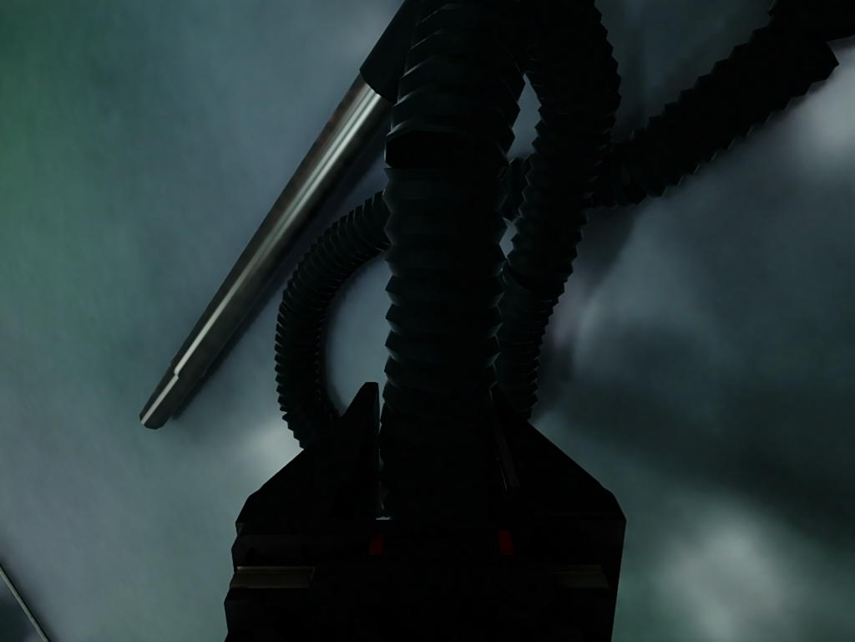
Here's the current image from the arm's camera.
the silver vacuum wand seen at column 216, row 327 left/right of gripper	left
jaw tips to the silver vacuum wand seen at column 216, row 327 forward along the gripper's pointing direction	0.271 m
